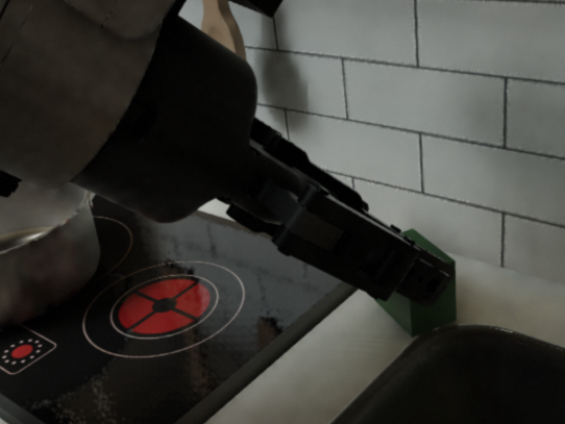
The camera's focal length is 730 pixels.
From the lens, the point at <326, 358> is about 35.8 centimeters away.
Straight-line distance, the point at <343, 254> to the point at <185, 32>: 9.8 centimeters.
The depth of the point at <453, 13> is 35.8 centimeters.
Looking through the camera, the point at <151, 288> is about 43.0 centimeters away.
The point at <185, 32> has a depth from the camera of 26.3 centimeters.
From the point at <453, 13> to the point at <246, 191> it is 15.6 centimeters.
